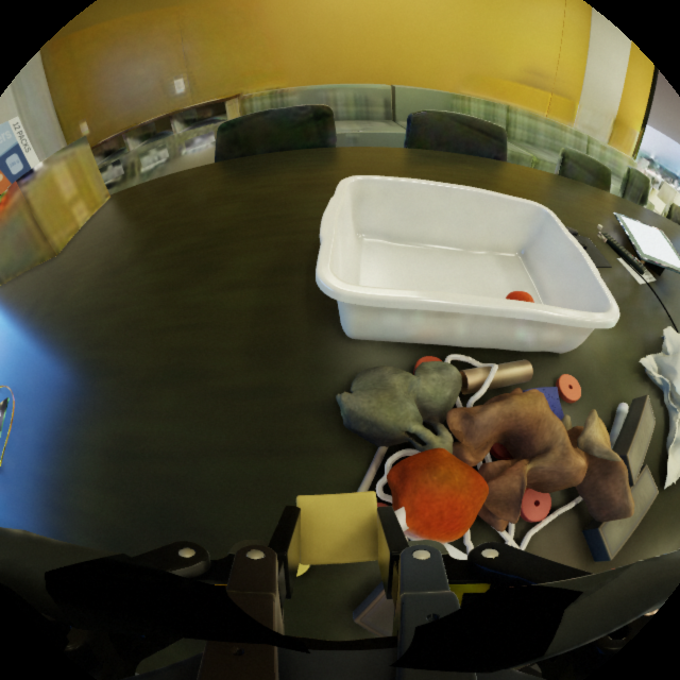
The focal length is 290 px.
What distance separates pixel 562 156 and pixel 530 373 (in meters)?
1.27

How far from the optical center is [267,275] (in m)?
0.41

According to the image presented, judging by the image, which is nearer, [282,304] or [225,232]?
[282,304]

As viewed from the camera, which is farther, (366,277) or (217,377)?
(366,277)

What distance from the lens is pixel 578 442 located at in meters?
0.19

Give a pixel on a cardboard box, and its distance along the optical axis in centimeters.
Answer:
(58,216), 52.8 centimeters

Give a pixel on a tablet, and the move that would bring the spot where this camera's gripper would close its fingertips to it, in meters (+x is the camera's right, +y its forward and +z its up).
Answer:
[647, 240], offset (0.916, 0.360, 0.375)

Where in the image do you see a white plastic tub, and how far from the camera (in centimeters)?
(495, 242), 42.5 centimeters

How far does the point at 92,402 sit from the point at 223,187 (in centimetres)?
60.6

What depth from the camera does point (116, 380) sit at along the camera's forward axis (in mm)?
304

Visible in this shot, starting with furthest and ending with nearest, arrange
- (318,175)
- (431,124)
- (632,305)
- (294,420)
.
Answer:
(431,124) → (318,175) → (632,305) → (294,420)

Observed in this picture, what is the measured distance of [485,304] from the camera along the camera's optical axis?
230mm

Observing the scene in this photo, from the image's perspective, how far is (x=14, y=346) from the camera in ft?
1.13

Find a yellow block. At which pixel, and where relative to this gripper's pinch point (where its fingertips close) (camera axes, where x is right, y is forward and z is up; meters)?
(340,531), offset (0.001, -0.008, 0.003)

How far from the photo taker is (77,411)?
0.27 meters

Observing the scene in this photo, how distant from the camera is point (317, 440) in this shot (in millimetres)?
266

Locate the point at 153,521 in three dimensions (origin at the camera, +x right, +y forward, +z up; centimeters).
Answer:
(-18.8, 20.7, -18.3)

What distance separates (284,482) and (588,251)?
75.5cm

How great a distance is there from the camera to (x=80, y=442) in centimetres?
24.8

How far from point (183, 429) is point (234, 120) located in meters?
0.96

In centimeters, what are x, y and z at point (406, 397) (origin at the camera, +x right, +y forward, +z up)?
(6.1, 25.7, -5.3)

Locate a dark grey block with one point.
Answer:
(638, 440)
